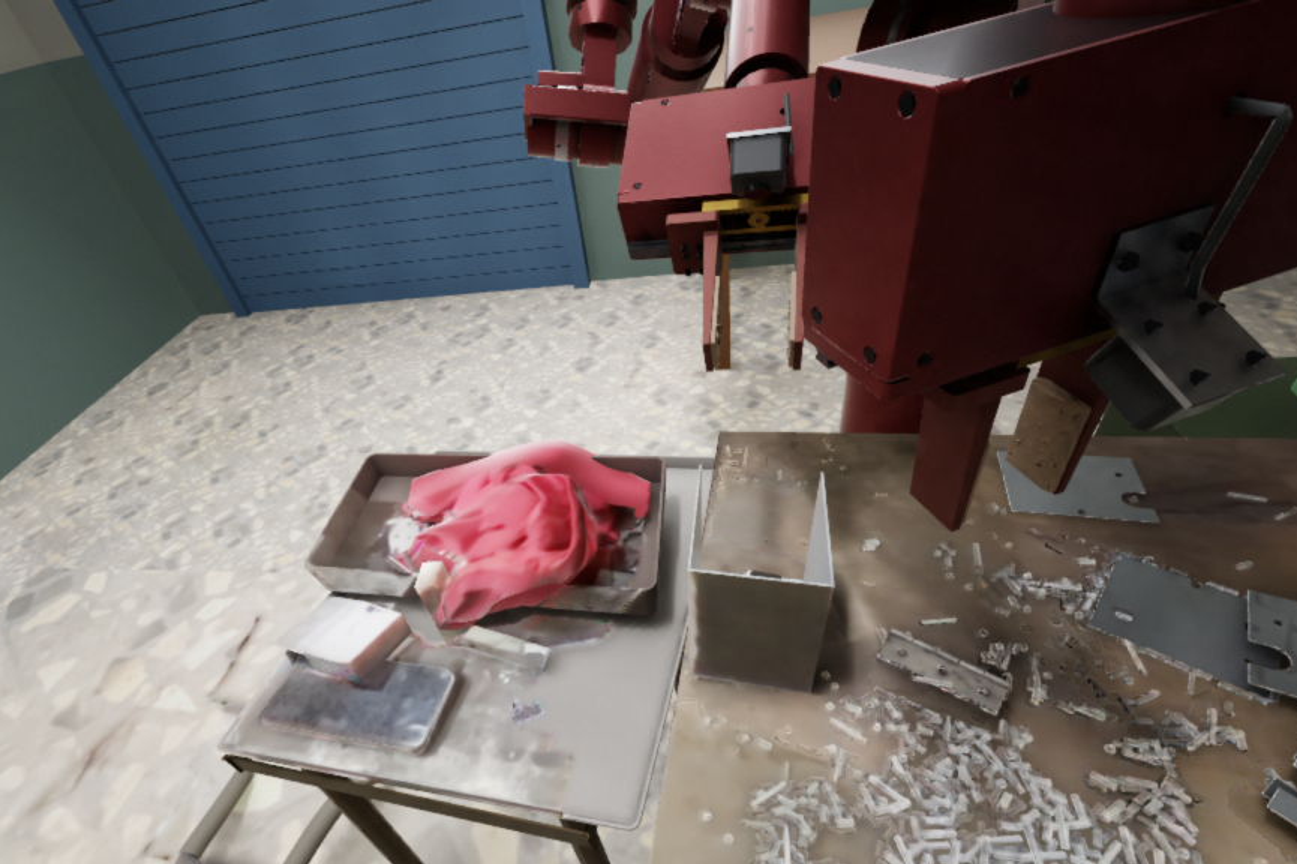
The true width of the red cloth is 9.8 in.
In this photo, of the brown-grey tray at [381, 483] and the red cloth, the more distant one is the brown-grey tray.
